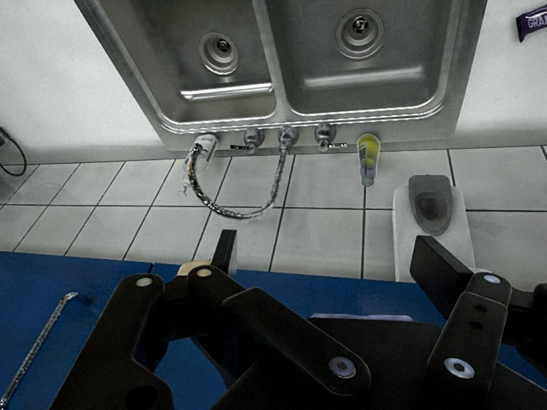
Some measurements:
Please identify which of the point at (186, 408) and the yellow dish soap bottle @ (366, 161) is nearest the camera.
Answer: the point at (186, 408)
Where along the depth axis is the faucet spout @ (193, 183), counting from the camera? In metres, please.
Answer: 0.682 metres
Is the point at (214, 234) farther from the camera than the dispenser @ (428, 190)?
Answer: yep
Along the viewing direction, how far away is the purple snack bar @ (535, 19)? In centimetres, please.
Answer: 58.0 centimetres
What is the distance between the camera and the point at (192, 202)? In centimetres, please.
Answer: 93.5 centimetres
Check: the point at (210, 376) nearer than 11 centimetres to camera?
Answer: nope
